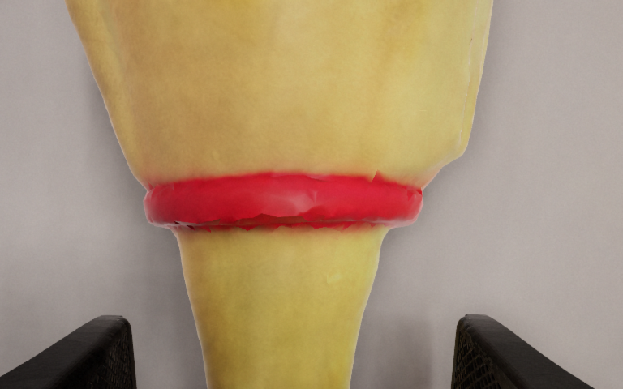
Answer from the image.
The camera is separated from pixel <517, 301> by 145 mm.
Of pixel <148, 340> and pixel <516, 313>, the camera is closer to pixel <516, 313>.
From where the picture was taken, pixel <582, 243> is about 141 mm away.
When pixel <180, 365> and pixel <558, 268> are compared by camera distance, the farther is pixel <180, 365>.
